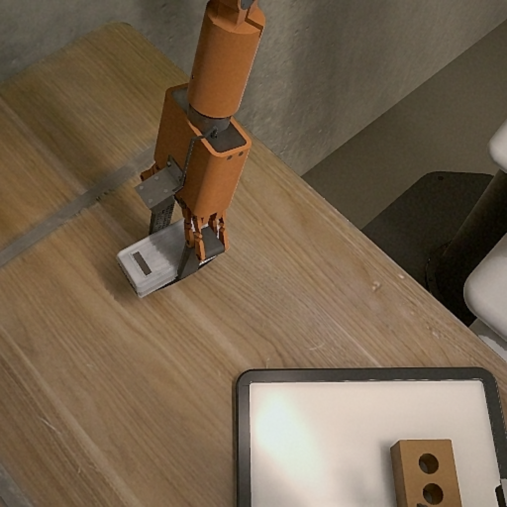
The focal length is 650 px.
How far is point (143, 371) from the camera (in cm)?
69.5
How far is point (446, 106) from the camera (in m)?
2.03
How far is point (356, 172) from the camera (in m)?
1.89
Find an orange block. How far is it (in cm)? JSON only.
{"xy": [430, 450], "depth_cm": 62.8}
